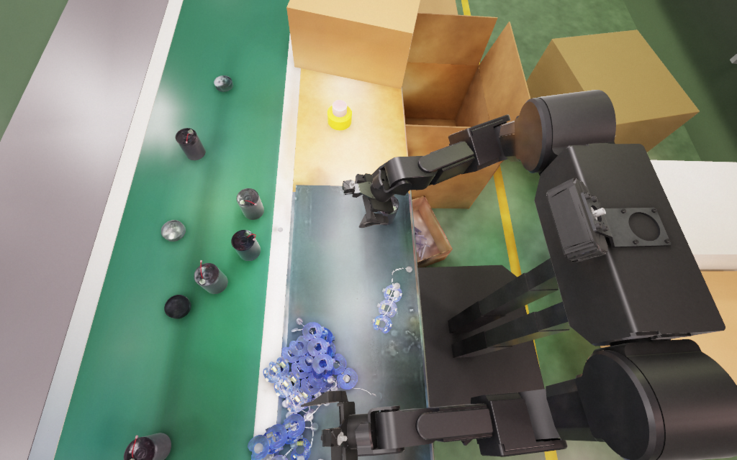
Input: Using depth, how far is the dark grey cylinder at (187, 143) from the small brown cardboard box at (442, 243)? A rough figure will do.
Output: 4 ft
Input: Find the real distance, not the image one, between pixel (729, 208) and pixel (296, 208). A rough figure will do.
Output: 6 ft
Input: Which of the two, the dark grey cylinder at (187, 143) or pixel (636, 367), is further from the camera?
Output: The dark grey cylinder at (187, 143)
Input: Which one's nearer, pixel (549, 299) or pixel (44, 448)?
Output: Pixel (44, 448)
Input: Tell me the distance from the camera to the small brown cardboard box at (442, 243). A rough figure will do.
Output: 6 ft
Input: how far away is pixel (497, 223) from the camera in this shot
A rough figure will do.
Output: 6 ft
